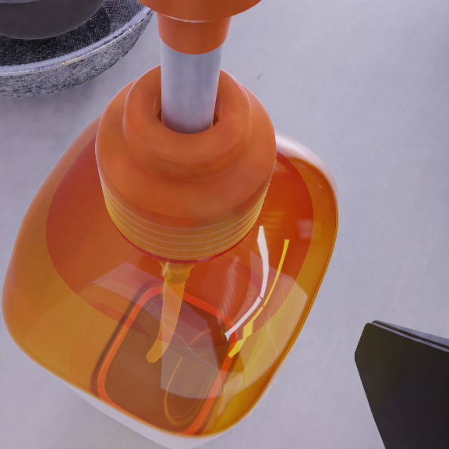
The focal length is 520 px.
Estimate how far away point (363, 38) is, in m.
0.422
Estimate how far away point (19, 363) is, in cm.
31.1
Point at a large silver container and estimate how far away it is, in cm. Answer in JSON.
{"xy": [55, 83], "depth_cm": 33.4}
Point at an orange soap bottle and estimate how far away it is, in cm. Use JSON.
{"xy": [149, 305], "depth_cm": 11.4}
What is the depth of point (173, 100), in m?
0.083
